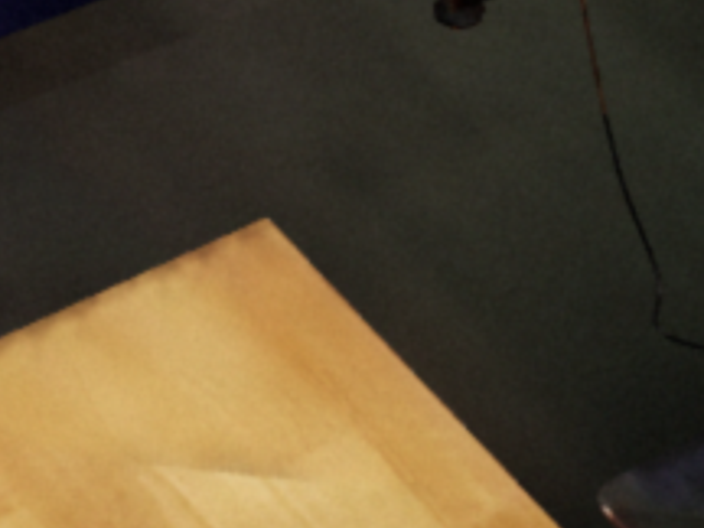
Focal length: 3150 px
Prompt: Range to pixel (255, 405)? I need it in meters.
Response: 2.25

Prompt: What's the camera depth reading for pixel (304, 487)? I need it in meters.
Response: 2.20

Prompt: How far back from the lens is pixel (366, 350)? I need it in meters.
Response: 2.29

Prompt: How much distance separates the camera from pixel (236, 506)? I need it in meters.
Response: 2.18

